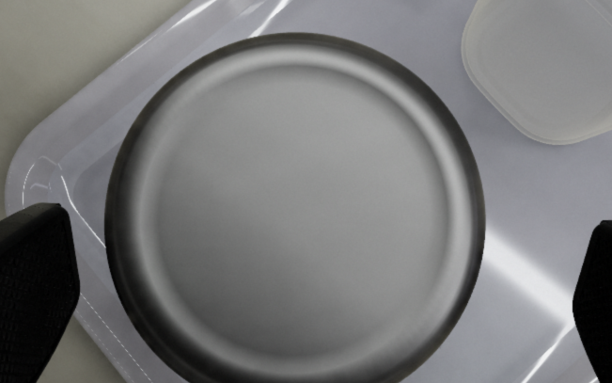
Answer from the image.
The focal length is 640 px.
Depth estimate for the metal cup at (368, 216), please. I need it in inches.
It's roughly 3.9 inches from the lens.
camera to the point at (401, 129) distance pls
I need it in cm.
It's roughly 10.1 centimeters from the lens.
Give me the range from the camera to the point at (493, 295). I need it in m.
Roughly 0.220 meters from the viewpoint.
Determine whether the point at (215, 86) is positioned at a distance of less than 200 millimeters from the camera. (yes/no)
Yes.
